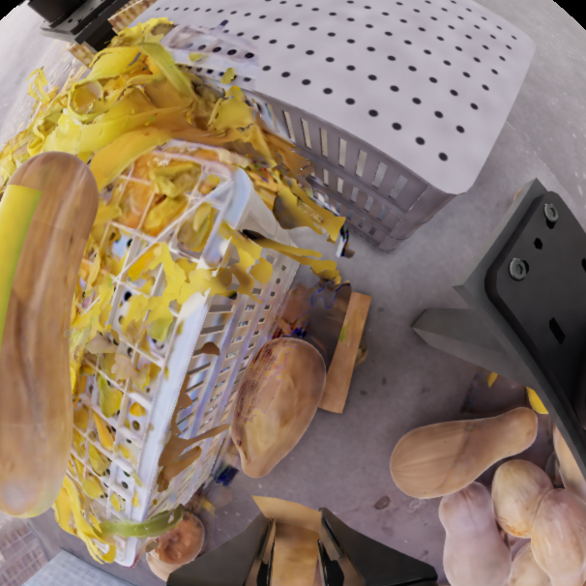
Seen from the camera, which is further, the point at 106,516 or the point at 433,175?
the point at 106,516

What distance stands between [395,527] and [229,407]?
0.419 metres

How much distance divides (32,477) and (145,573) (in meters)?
0.830

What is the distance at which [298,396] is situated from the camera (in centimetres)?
35.1

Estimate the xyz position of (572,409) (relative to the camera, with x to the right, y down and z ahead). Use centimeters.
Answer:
(14.3, 5.3, 8.6)

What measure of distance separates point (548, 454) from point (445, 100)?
2.186 ft

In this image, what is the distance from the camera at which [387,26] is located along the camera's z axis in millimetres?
195

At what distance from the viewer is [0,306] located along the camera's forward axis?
0.127 meters

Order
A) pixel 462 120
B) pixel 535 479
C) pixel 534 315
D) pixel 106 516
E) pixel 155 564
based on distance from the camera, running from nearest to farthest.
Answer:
pixel 534 315 < pixel 462 120 < pixel 106 516 < pixel 535 479 < pixel 155 564

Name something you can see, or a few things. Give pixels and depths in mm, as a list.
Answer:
- butternut squash (7,400): 121 mm
- white plastic crate (189,197): 203 mm
- perforated crate (327,30): 202 mm
- unpeeled squash (466,515): 312 mm

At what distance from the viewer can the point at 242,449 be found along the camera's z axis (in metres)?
0.387

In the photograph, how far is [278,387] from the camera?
0.349 m

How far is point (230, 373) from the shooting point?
1.215ft

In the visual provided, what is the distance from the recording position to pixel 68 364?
0.193m

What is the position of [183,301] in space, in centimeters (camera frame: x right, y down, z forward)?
(-8.0, 0.5, 19.8)

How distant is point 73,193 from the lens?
0.537 feet

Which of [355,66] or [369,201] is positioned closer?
[355,66]

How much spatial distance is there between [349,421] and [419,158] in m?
0.413
